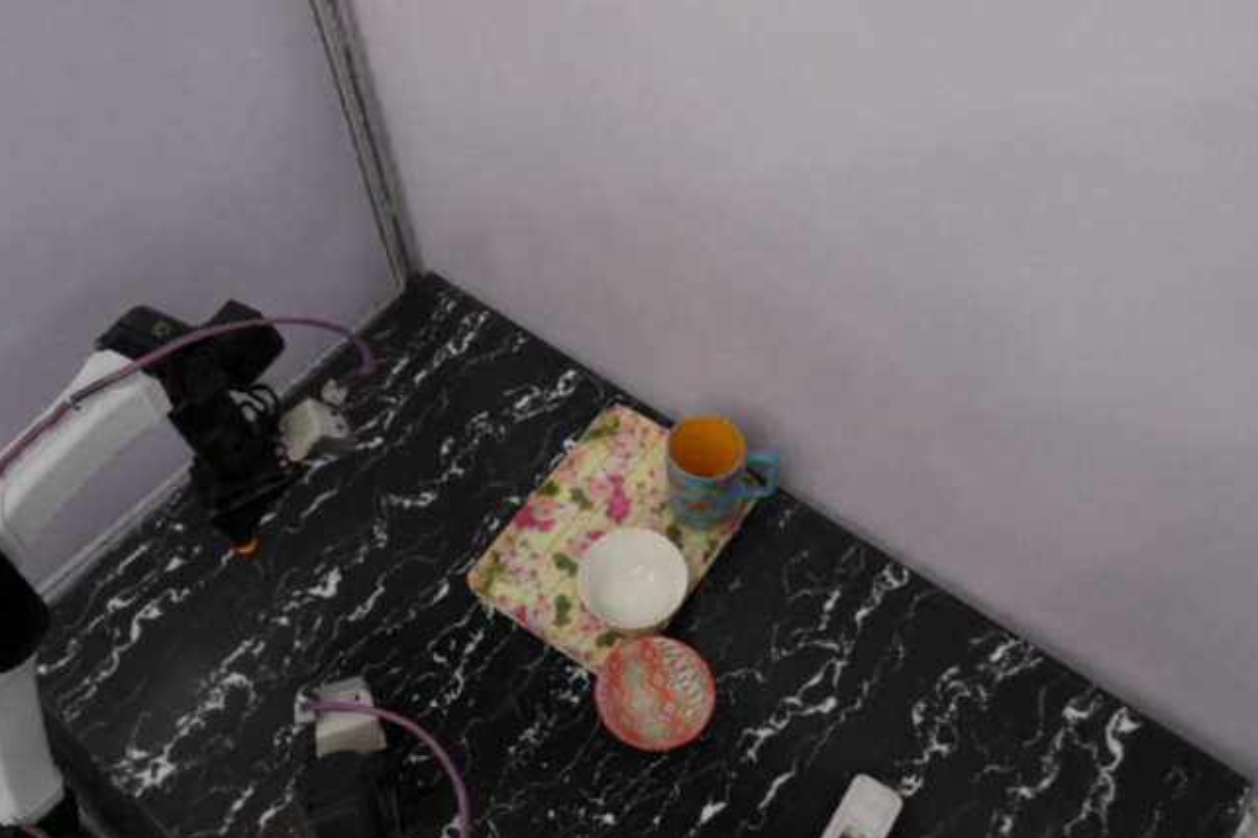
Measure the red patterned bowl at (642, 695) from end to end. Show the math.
True size ≈ 11.8 cm
Edges: (594, 693), (714, 693)
Size in pixels = 714 − 594 = 120 px
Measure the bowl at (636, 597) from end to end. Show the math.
True size ≈ 11.9 cm
Edges: (593, 618), (671, 540)
Size in pixels = √((671 − 593)² + (618 − 540)²) = 110 px
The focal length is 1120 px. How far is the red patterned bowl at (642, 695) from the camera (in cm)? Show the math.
Distance = focal length × true size ÷ size in pixels = 1120 × 11.8 ÷ 120 = 110.1 cm
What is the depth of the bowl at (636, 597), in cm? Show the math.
Distance = focal length × true size ÷ size in pixels = 1120 × 11.9 ÷ 110 = 121.2 cm
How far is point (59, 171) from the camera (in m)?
1.07
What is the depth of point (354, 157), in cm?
135.7
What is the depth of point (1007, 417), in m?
0.98
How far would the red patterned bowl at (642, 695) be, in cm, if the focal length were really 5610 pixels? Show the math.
Distance = focal length × true size ÷ size in pixels = 5610 × 11.8 ÷ 120 = 551.6 cm
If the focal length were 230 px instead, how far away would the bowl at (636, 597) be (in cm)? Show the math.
Distance = focal length × true size ÷ size in pixels = 230 × 11.9 ÷ 110 = 24.9 cm
